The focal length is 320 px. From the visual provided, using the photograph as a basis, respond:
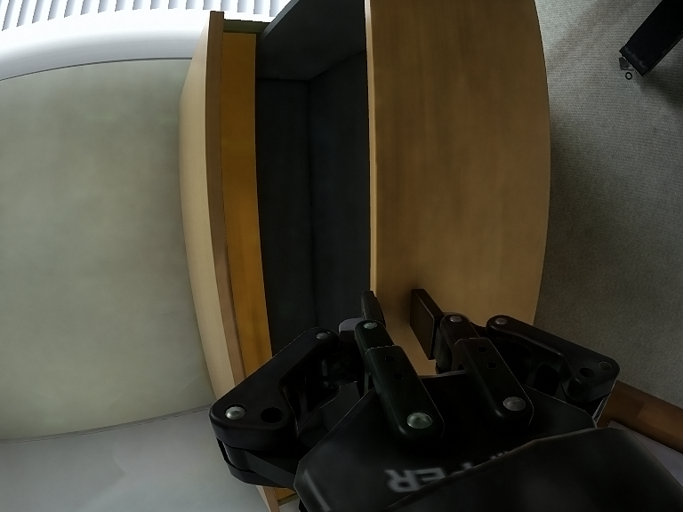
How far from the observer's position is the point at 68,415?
63.0cm

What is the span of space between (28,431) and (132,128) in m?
0.98

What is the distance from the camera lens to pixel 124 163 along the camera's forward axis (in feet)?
2.03

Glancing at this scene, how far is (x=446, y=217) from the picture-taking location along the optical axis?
170 millimetres

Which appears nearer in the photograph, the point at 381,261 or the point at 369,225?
the point at 381,261

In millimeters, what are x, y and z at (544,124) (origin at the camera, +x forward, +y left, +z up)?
(225, -178, 115)

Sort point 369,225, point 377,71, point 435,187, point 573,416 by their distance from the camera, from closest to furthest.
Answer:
point 573,416
point 377,71
point 435,187
point 369,225

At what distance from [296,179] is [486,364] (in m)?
0.50

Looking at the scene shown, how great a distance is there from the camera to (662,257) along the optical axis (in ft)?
1.45

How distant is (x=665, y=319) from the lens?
1.448 ft

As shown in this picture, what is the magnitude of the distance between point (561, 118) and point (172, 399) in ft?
4.32

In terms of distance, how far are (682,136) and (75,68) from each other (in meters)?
1.33

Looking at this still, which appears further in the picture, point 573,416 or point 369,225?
point 369,225

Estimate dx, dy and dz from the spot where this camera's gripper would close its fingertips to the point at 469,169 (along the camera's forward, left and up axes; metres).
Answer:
(0.006, -0.048, 0.078)

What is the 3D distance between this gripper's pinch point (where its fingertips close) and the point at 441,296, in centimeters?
3.4

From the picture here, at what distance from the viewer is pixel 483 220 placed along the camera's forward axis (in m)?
0.19

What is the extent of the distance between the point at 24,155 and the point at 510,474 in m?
0.91

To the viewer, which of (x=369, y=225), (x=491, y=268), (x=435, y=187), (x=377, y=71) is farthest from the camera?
(x=369, y=225)

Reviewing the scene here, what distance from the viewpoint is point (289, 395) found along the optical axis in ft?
0.30

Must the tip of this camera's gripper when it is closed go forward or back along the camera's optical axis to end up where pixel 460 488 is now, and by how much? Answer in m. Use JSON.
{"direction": "back", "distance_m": 0.136}

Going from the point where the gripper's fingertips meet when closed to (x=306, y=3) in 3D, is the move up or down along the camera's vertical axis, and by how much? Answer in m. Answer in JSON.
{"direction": "up", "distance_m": 0.268}

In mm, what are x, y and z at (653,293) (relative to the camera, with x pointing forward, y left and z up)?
(468, -691, -84)

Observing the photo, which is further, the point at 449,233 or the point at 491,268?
the point at 491,268

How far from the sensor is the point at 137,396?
0.76 m

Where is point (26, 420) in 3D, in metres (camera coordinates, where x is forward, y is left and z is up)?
(0.540, 0.961, -0.503)

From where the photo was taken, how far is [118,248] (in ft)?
2.17

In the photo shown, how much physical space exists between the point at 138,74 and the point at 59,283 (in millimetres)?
547
